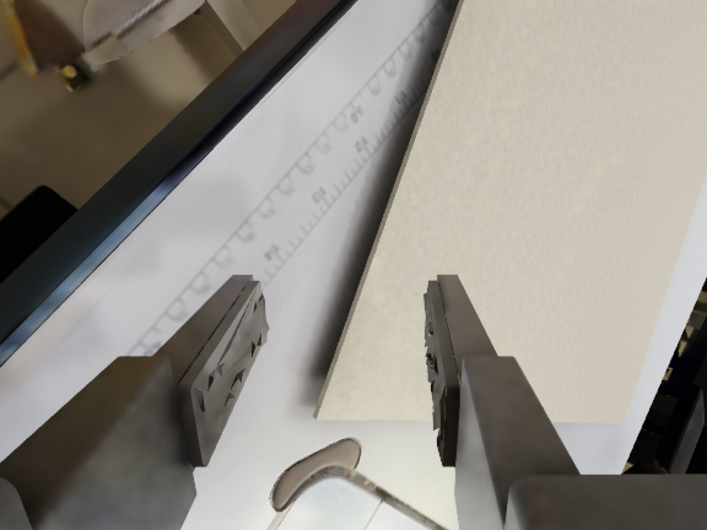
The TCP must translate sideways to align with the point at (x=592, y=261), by 6 in to the right.
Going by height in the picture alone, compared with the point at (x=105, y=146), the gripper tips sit lower.
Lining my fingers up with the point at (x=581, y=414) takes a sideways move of 6 in to the right.
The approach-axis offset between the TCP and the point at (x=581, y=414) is 8 in.
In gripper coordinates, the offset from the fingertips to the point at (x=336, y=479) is 1 in to the left, 4 in down and 2 in forward.
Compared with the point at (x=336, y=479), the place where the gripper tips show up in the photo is higher.
